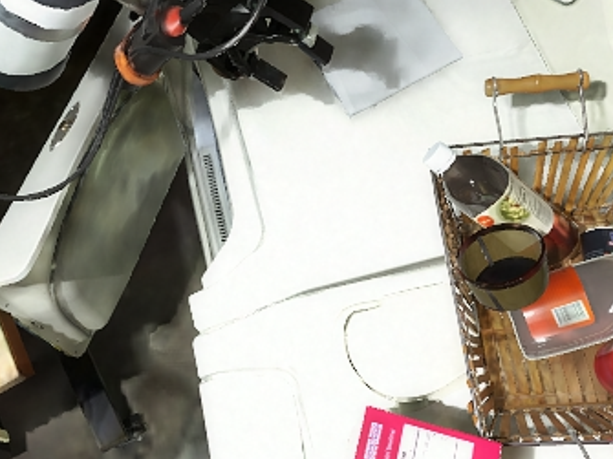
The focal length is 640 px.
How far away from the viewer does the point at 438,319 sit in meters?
0.756

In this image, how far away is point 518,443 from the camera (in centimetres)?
60.1

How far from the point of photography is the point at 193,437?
1589 millimetres

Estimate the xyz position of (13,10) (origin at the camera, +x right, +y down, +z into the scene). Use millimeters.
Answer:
(-237, -176, 499)

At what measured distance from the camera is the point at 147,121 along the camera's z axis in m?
1.121

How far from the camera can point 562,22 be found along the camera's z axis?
902 mm

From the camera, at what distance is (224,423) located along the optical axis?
783 mm

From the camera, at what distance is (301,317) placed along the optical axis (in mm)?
775

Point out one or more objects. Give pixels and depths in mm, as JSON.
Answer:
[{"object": "clear bottle", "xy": [606, 308], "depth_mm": 666}, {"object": "wicker basket", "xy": [513, 394], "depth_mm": 713}]

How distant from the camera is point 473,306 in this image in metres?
0.763
